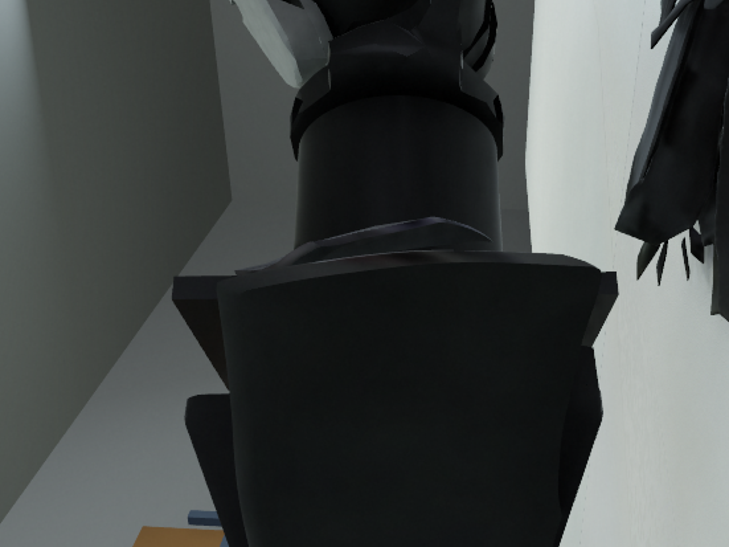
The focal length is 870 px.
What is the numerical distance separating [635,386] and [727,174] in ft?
1.347

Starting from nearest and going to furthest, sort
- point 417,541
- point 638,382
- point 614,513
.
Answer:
1. point 417,541
2. point 638,382
3. point 614,513

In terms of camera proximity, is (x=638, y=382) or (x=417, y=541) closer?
(x=417, y=541)

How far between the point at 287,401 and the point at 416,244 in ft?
0.132

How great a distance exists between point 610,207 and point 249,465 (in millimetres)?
1005

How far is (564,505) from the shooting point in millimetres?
184

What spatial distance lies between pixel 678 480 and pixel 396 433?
0.589 meters

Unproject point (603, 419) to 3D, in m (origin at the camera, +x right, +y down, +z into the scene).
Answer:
(0.296, 0.180, 1.050)

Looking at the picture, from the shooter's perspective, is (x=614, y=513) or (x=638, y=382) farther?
(x=614, y=513)

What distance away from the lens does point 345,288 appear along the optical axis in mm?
110

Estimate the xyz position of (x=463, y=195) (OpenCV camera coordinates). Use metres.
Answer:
(0.025, -0.020, 0.221)

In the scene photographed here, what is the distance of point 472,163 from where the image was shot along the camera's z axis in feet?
0.747

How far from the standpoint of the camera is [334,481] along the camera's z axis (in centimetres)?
13.4

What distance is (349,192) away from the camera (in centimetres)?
21.9

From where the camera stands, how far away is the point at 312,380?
4.72 inches

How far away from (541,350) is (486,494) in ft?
0.111

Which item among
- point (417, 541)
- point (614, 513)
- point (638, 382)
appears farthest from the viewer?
point (614, 513)

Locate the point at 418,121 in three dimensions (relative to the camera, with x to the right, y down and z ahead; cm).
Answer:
(1.4, -3.9, 22.5)

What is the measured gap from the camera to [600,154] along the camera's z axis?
119.9 centimetres

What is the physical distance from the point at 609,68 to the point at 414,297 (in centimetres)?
111.4

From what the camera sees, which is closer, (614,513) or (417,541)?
(417,541)

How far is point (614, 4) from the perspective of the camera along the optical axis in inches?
44.13

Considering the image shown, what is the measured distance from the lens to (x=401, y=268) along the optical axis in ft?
0.357
